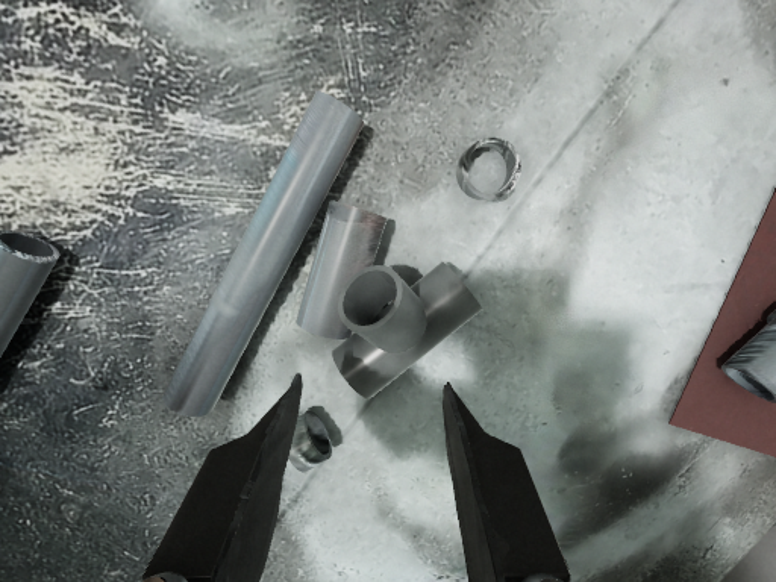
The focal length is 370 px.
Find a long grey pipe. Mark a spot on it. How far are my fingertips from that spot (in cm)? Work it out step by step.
Where the fingertips would meet: at (370, 384), depth ≈ 11.9 cm
Long grey pipe: at (238, 294), depth ≈ 14.9 cm
Ahead = object depth − fingertip depth = 14.9 − 11.9 = 3.0 cm
Right of the fingertips ≈ -5.4 cm
Down from the fingertips ≈ -2.8 cm
Straight-line distance = √(ahead² + right² + down²) = √(3.0² + (-5.4)² + (-2.8)²) = 6.8 cm
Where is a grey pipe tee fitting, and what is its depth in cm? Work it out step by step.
Pixel: (425, 322)
Edges: (333, 359), (450, 266)
Size in pixels = √((450 − 333)² + (359 − 266)²) = 149 px
Real size ≈ 6.2 cm
Distance = focal length × real size / size in pixels = 370 × 6.2 / 149 = 15.4 cm
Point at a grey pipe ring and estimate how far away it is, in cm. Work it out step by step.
Pixel: (513, 165)
Edges: (468, 148), (510, 190)
Size in pixels = √((510 − 468)² + (190 − 148)²) = 59 px
Real size ≈ 2.5 cm
Distance = focal length × real size / size in pixels = 370 × 2.5 / 59 = 15.7 cm
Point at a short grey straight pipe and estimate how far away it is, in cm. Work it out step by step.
Pixel: (358, 243)
Edges: (319, 336), (359, 208)
Size in pixels = √((359 − 319)² + (336 − 208)²) = 134 px
Real size ≈ 5.3 cm
Distance = focal length × real size / size in pixels = 370 × 5.3 / 134 = 14.6 cm
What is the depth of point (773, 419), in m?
0.193
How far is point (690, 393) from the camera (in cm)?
18.8
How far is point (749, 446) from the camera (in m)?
0.195
